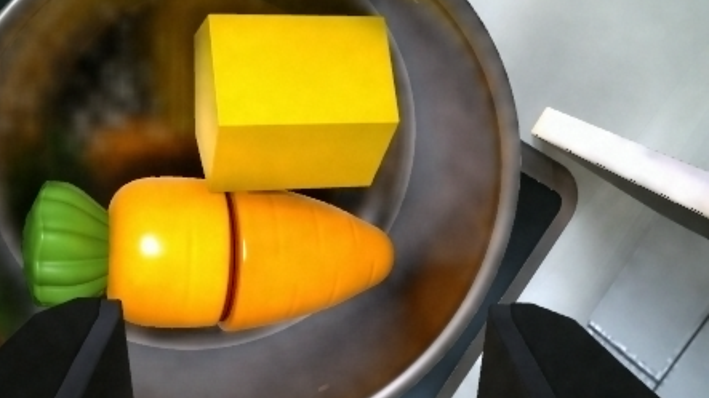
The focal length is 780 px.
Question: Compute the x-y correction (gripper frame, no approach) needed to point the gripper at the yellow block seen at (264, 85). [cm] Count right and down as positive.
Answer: (-0.8, -2.5)

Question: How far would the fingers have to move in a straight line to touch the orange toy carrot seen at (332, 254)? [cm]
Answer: 7.6

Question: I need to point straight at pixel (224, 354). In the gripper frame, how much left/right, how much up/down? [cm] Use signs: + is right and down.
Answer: (-2.1, 5.4)

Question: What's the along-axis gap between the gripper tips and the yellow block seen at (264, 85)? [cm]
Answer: 6.8

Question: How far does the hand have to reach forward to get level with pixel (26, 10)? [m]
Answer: 0.040

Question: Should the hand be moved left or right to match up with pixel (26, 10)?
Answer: left

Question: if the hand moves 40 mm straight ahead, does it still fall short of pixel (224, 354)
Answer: yes

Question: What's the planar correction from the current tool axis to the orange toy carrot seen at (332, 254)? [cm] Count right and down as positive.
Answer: (0.7, 1.7)

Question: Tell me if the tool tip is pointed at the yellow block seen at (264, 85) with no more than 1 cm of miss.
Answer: no

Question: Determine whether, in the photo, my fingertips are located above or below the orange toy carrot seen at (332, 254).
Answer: below

